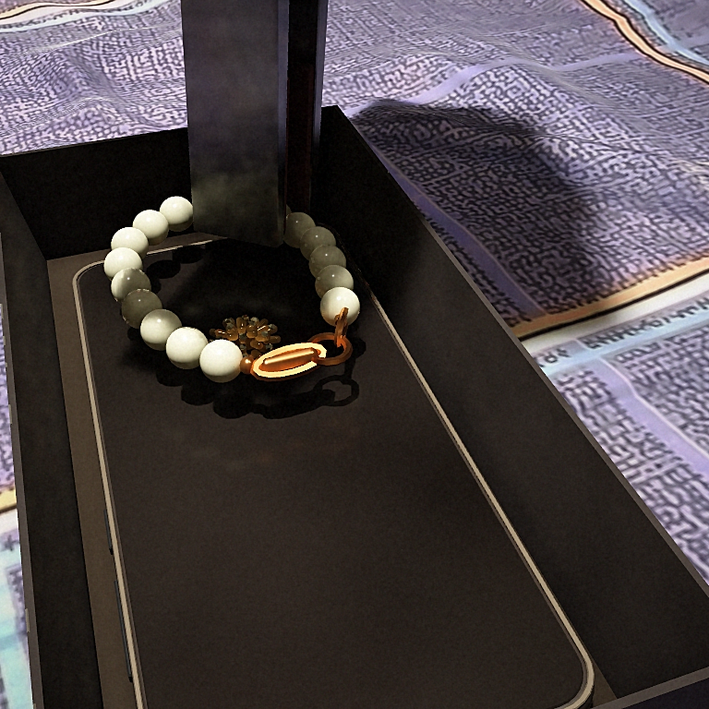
- the beaded bracelet at column 301, row 363 observed depth: 20.1 centimetres
- more distant of the spot at pixel column 18, row 398 / the spot at pixel column 429, row 101: The spot at pixel column 429, row 101
- the spot at pixel column 188, row 392 distance from viewpoint: 21.4 centimetres
- distance camera to the spot at pixel column 90, row 516: 19.8 centimetres
- real distance the beaded bracelet at column 301, row 363 to the spot at pixel column 18, row 398: 5.9 centimetres
- the spot at pixel column 268, row 284 depth beyond the spot at pixel column 201, row 10: 3.7 centimetres
